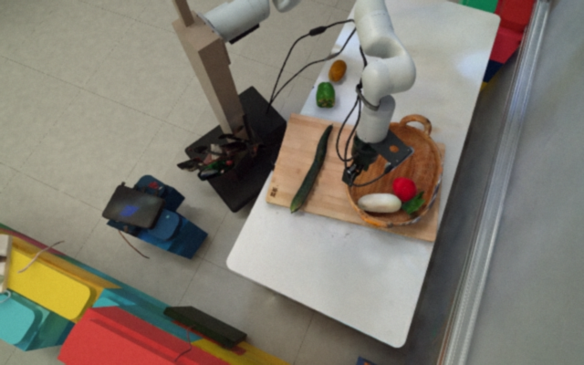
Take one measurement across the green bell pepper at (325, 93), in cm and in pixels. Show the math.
Real size ≈ 9.5 cm
Edge pixels: (325, 82), (325, 107)
Size in the image = 107 − 82 = 25 px
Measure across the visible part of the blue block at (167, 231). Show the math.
Real size ≈ 15.5 cm
Edge pixels: (159, 247), (177, 214)
Size in the image = √((177 − 159)² + (247 − 214)²) = 38 px
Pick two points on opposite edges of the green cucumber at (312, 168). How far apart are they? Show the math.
Real size ≈ 34.2 cm
Edge pixels: (293, 212), (332, 126)
Size in the image = √((332 − 293)² + (212 − 126)²) = 94 px
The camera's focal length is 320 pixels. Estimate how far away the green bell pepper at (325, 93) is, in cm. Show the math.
Distance = focal length × real size / size in the image = 320 × 9.5 / 25 = 121.6 cm
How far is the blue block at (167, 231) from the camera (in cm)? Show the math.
Distance = focal length × real size / size in the image = 320 × 15.5 / 38 = 130.5 cm
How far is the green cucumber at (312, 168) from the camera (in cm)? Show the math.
Distance = focal length × real size / size in the image = 320 × 34.2 / 94 = 116.4 cm
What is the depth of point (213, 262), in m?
1.59
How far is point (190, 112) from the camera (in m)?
1.90
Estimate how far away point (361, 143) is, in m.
0.80
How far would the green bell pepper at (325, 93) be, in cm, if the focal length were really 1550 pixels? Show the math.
Distance = focal length × real size / size in the image = 1550 × 9.5 / 25 = 589.0 cm
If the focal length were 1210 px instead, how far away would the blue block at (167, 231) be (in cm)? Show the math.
Distance = focal length × real size / size in the image = 1210 × 15.5 / 38 = 493.6 cm
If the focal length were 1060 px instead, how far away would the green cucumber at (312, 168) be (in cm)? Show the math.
Distance = focal length × real size / size in the image = 1060 × 34.2 / 94 = 385.7 cm
